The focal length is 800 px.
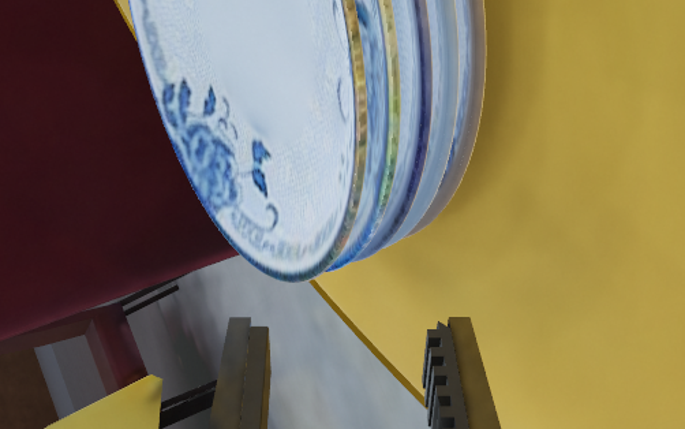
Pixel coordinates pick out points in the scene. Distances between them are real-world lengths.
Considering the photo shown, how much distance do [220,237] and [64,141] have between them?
209mm

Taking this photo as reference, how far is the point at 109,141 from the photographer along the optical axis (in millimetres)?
925

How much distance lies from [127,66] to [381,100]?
31.56 inches

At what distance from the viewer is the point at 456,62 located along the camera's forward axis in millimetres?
200

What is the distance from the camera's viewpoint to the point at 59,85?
922 millimetres

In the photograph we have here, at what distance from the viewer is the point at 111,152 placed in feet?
3.030

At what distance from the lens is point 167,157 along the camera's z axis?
3.081 ft

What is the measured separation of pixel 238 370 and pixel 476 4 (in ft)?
0.392

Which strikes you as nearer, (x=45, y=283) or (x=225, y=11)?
(x=225, y=11)

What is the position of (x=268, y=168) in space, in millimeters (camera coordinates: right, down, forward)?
(-26, -16, 276)

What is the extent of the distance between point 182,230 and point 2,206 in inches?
7.86

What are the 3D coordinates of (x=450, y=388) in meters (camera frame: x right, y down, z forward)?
(0.016, 0.026, 0.121)

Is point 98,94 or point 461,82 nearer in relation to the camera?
point 461,82

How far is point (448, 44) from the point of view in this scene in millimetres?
199

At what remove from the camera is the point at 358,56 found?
0.598 feet

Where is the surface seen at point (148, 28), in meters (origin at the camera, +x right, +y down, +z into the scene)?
(-0.077, -0.074, 0.314)

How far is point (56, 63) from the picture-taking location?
3.037 ft

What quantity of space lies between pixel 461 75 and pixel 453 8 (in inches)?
1.21

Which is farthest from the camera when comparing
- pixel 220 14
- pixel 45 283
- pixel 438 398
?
pixel 45 283

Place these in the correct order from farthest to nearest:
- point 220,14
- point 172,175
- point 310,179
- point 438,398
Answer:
1. point 172,175
2. point 220,14
3. point 310,179
4. point 438,398

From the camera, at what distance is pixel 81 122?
3.022ft

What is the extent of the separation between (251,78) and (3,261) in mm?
702

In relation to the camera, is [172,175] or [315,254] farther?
[172,175]
